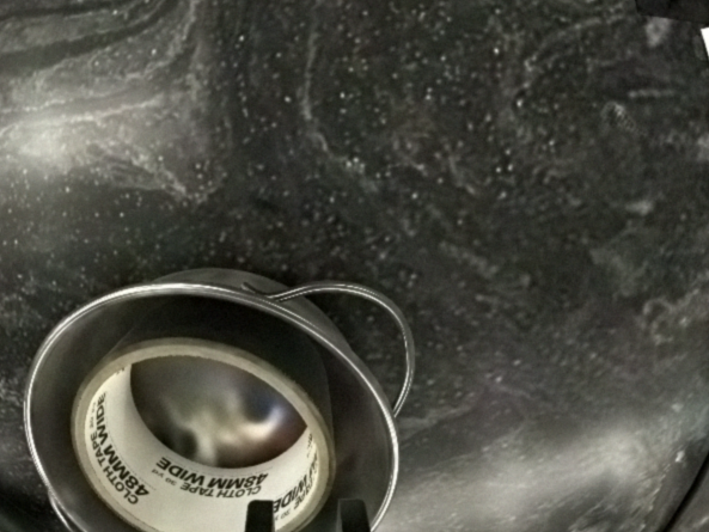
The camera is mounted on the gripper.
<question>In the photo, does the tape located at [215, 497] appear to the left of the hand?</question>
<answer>Yes.</answer>
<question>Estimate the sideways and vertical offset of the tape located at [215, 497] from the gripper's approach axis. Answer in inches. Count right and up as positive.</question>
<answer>-1.4, -1.4</answer>
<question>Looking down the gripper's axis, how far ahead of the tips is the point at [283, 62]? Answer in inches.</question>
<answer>3.0</answer>
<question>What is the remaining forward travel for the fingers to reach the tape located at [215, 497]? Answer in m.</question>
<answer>0.053</answer>
